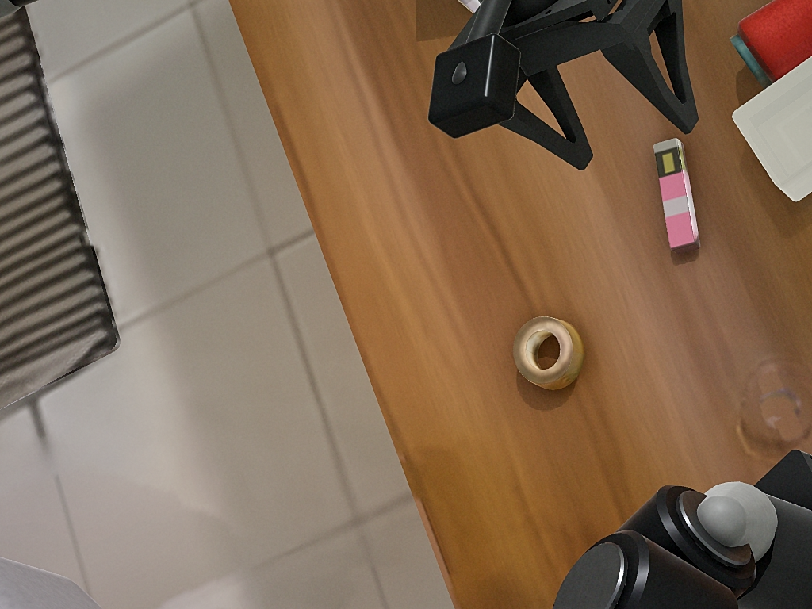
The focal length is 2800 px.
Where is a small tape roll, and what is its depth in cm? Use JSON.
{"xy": [524, 350], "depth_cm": 181.1}
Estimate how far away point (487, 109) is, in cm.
138.5
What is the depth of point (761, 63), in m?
1.76
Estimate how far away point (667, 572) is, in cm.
115.9
